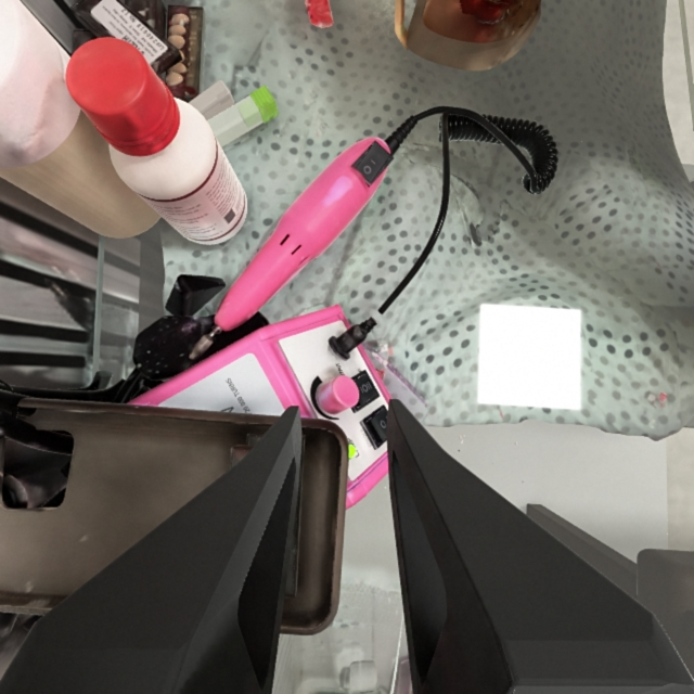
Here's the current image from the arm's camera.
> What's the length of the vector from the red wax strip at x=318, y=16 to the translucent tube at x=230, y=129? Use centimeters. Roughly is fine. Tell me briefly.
The distance is about 9 cm.
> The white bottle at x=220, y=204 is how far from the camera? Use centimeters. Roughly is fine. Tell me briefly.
19 cm from the camera.
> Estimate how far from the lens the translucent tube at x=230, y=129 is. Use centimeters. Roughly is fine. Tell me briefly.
I'd say 22 cm.
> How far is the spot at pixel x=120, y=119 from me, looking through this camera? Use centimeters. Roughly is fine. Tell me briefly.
I'd estimate 13 cm.
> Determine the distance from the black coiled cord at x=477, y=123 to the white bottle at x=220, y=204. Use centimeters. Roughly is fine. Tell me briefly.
That's roughly 15 cm.
